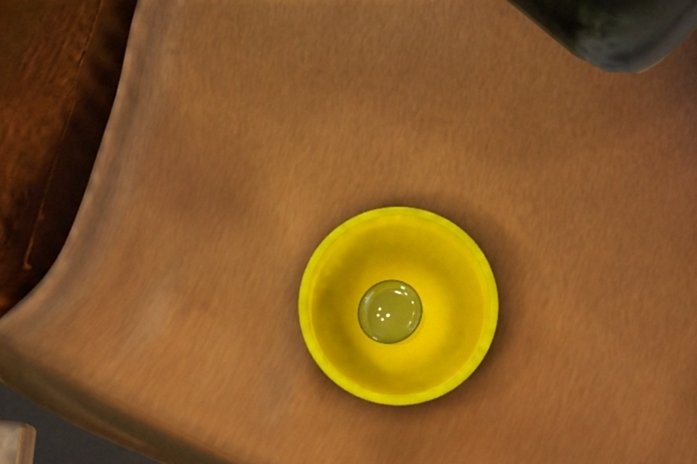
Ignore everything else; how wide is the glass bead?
2.1 cm

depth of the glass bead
77.2 cm

